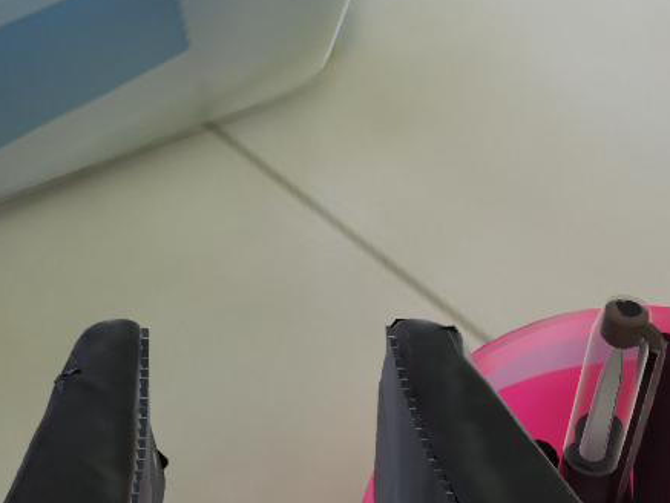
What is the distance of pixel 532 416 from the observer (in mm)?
283

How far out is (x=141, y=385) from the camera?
9.4 centimetres

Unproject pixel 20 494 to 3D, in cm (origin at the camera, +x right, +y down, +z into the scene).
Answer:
(-1.8, 1.4, 7.9)

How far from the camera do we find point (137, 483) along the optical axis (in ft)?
0.27

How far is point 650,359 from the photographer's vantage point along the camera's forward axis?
0.25 meters

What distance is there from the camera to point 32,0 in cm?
32.4

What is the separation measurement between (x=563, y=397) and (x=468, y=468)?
0.653ft

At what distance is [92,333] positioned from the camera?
9.8 centimetres

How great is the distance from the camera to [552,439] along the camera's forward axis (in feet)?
0.97

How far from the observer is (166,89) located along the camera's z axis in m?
0.40

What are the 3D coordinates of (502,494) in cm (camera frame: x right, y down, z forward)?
(1.0, 1.4, 8.3)

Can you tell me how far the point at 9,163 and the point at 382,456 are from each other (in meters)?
0.30

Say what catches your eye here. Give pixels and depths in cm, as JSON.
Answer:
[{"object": "clear pen", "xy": [607, 376], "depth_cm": 25.6}]
